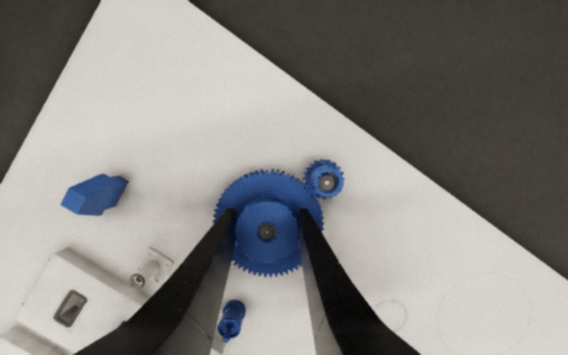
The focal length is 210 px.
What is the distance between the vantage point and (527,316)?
13.6cm

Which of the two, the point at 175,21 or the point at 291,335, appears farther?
the point at 291,335

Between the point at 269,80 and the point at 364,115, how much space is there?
60mm

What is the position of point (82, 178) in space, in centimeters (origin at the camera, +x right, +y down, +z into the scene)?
(-11.9, 0.0, 12.4)

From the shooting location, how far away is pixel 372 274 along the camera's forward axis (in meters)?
0.132

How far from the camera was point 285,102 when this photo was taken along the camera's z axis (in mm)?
119

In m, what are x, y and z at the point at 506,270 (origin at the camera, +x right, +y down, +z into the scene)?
(0.141, 0.059, 0.132)

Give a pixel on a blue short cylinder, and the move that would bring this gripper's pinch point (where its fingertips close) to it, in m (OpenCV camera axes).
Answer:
(235, 306), offset (-0.019, 0.060, 0.018)

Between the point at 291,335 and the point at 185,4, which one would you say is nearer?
the point at 185,4

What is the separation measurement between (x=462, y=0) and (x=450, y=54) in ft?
0.097

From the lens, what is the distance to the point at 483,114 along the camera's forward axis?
0.417ft

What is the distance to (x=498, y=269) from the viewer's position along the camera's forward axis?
0.132 m

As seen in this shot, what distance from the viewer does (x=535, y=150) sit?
130 mm

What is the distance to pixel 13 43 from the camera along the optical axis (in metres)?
0.121

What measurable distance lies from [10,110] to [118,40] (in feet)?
0.266

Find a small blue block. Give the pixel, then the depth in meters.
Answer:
[100,186], 0.106 meters

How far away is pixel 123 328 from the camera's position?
2.31 inches

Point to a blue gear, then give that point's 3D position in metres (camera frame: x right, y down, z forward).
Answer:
[333,192], at (0.025, 0.008, 0.105)

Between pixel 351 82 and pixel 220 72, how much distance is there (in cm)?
7.6
